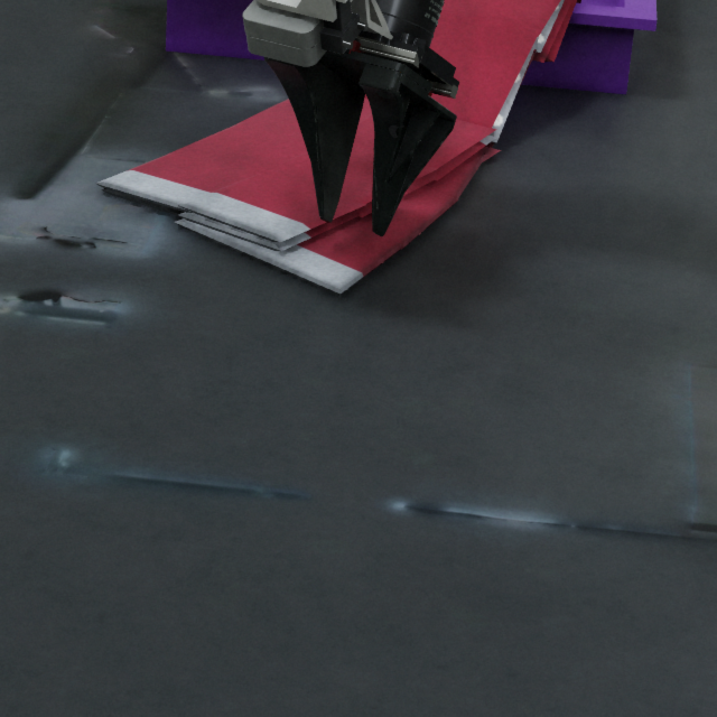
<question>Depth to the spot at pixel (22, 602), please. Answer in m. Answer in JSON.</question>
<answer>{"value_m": 1.06}</answer>
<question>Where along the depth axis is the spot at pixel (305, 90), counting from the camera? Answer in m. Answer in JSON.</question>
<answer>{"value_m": 1.35}</answer>
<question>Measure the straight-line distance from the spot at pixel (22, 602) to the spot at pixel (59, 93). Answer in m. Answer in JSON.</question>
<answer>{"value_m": 0.64}</answer>
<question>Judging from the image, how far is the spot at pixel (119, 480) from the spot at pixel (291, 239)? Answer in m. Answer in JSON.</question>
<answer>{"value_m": 0.29}</answer>
